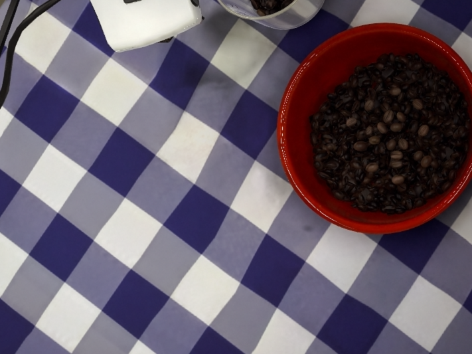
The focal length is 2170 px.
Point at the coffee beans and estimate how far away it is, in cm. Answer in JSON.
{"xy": [372, 95], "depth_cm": 170.3}
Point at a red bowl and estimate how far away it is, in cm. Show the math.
Location: (330, 69)
Edges: (374, 23), (374, 233)
Apparent size = 233 − 23 = 210 px
Real size ≈ 16.3 cm
Distance = focal length × real size ÷ apparent size = 2170 × 16.3 ÷ 210 = 168.4 cm
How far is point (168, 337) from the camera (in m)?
1.758
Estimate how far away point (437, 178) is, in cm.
167.9
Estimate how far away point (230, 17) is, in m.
1.780
